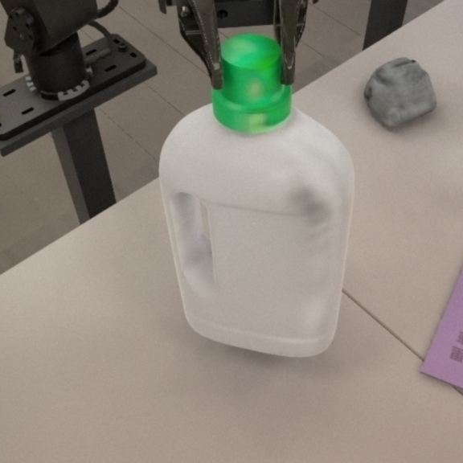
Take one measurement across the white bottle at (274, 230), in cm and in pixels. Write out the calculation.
True size ≈ 12.0 cm
Edges: (168, 226), (349, 233)
Apparent size = √((349 − 168)² + (233 − 226)²) = 181 px
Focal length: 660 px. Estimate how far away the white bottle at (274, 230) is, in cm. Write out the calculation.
Depth = focal length × true size ÷ apparent size = 660 × 12.0 ÷ 181 = 43.8 cm
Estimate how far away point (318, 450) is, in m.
0.52
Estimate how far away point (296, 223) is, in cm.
40.1
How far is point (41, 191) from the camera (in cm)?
163.7
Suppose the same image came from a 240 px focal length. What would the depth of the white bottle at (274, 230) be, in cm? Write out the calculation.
Depth = focal length × true size ÷ apparent size = 240 × 12.0 ÷ 181 = 15.9 cm
